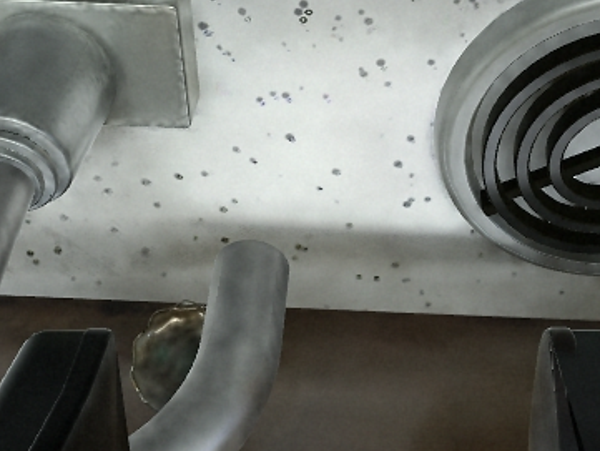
true distance the spot at pixel 371,9 to the spot at pixel 550,115 (m) = 0.071
more distant of the spot at pixel 507,277 / the spot at pixel 371,9 = spot at pixel 507,277
greater camera distance (the spot at pixel 157,383, the spot at pixel 386,243) = spot at pixel 386,243
which farther the spot at pixel 550,115 vs the spot at pixel 316,218 = spot at pixel 316,218
the spot at pixel 489,152 distance to camera (m) = 0.371
